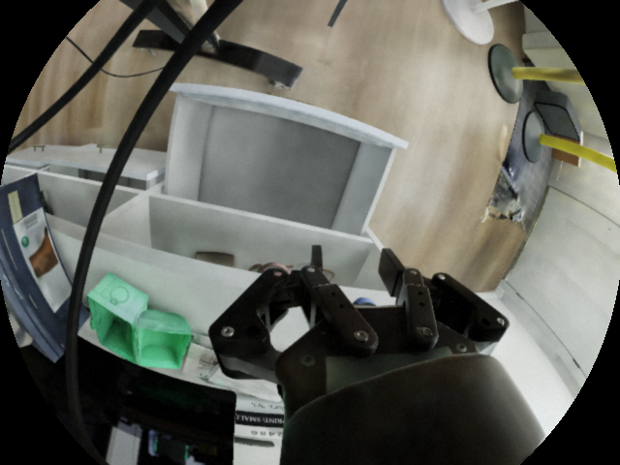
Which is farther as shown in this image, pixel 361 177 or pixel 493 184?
pixel 493 184

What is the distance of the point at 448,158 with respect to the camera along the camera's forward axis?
0.80 m

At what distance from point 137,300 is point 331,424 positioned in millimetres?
295

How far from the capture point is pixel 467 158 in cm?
80.3

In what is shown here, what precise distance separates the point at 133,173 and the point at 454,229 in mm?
1335

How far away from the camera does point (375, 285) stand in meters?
0.43

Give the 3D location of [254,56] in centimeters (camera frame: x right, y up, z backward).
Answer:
(-15.6, 49.2, -45.0)

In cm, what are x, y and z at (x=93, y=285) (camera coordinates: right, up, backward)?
(-35.0, -8.5, -21.5)

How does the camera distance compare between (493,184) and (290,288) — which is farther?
(493,184)

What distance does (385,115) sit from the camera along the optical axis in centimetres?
70.2

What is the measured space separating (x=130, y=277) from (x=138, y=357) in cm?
13.5

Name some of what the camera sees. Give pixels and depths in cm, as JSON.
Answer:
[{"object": "yellow barrier post", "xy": [512, 95], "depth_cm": 60.6}, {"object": "green storage box", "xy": [150, 331], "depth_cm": 24.6}]

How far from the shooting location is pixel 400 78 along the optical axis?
63.3 centimetres

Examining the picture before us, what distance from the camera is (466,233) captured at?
3.304 feet

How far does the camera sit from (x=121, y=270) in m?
0.21

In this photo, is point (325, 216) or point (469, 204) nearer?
point (325, 216)

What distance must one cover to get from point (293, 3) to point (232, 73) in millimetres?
363

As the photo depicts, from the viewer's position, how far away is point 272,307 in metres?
0.12
